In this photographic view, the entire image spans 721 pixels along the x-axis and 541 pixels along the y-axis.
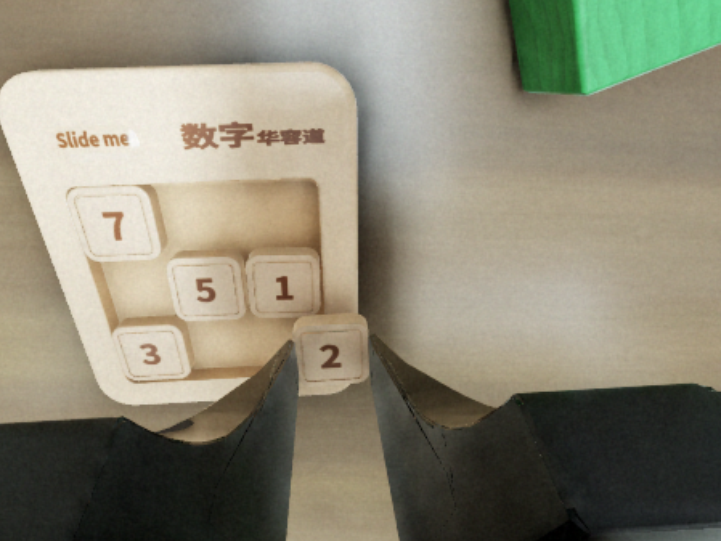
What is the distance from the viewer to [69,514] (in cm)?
2.8

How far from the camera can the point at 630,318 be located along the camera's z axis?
0.189m

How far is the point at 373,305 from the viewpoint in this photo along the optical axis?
0.170 meters

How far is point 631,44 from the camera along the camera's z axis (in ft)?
0.327

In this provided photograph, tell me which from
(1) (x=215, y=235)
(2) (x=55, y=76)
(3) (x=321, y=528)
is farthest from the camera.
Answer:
(3) (x=321, y=528)

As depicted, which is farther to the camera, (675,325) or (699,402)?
(675,325)

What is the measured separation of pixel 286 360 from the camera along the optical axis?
0.118 meters

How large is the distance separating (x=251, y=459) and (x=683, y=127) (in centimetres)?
18.4

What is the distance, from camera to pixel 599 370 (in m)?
0.202

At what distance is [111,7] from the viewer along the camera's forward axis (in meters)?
0.110

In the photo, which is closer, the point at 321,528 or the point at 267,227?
the point at 267,227

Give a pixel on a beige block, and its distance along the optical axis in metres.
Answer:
[346, 355], 0.145 metres

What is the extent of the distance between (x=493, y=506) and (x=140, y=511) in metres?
0.036

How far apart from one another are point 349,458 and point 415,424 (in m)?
0.156

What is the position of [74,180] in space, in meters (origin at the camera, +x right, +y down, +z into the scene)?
(-0.097, -0.030, 0.120)

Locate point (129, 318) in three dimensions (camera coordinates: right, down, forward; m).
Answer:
(-0.097, 0.020, 0.152)

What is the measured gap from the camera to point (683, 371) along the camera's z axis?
0.208 meters

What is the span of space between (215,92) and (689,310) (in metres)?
0.224
